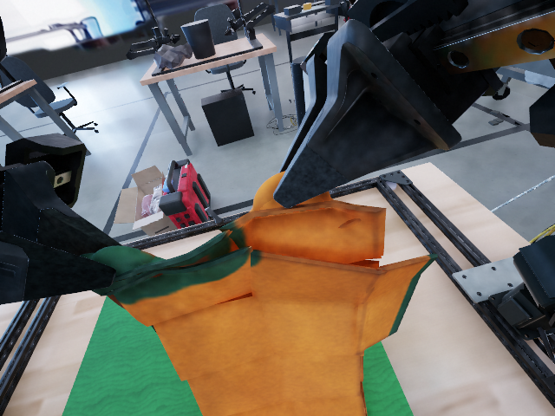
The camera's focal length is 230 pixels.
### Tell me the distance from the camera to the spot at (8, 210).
127 millimeters.

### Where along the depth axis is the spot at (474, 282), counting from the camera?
394 millimeters.

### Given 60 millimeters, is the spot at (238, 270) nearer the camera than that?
No.

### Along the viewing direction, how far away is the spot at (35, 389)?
421 millimeters.

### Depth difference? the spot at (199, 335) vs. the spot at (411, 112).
109 millimeters.

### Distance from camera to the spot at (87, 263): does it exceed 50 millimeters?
Yes.

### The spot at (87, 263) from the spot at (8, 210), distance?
58 millimeters.

